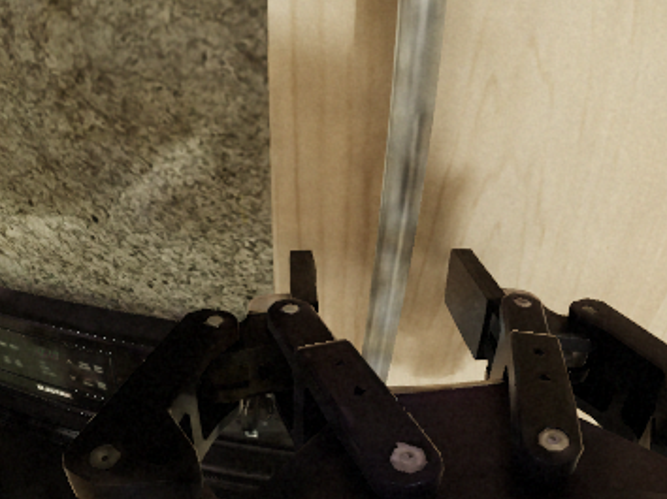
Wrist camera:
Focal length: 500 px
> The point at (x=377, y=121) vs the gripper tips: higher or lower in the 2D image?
Higher
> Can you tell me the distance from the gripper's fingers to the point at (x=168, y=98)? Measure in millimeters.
387 mm
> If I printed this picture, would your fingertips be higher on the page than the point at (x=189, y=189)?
No
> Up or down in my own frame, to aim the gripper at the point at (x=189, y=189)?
Down
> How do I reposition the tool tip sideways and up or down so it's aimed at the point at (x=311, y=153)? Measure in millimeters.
Left 23 mm, then up 40 mm
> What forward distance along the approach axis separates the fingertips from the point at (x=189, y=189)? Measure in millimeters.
379 mm
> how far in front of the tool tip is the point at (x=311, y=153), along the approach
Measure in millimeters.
11 mm
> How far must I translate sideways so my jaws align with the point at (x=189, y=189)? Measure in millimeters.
Left 148 mm
